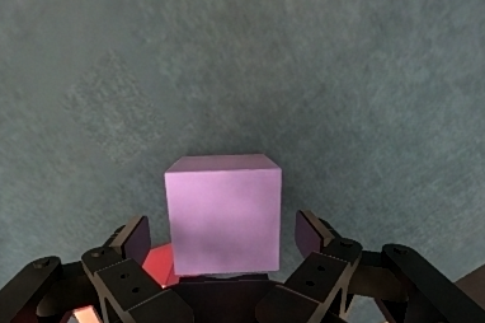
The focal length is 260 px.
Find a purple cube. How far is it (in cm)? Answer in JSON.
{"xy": [245, 233], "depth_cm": 16.3}
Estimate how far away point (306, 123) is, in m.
0.21
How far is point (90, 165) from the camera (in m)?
0.22
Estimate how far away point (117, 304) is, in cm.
6.9
